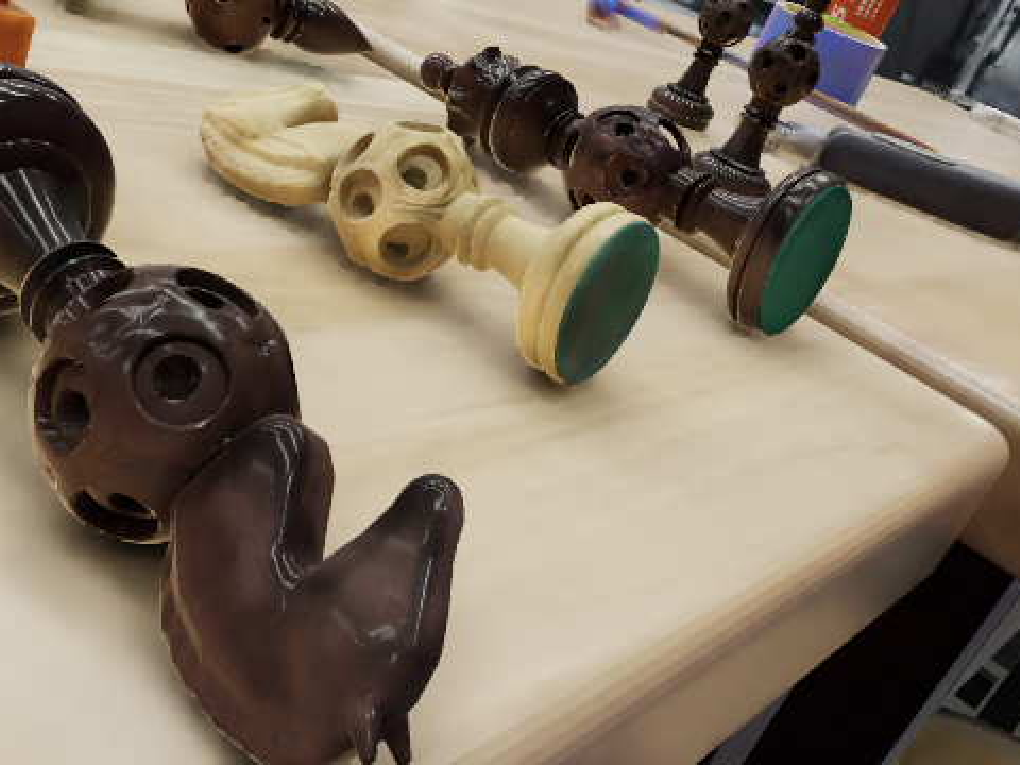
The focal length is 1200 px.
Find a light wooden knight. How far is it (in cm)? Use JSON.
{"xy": [372, 188], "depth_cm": 20.6}
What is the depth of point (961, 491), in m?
0.243
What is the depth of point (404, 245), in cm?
21.2
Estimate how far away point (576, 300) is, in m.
0.184
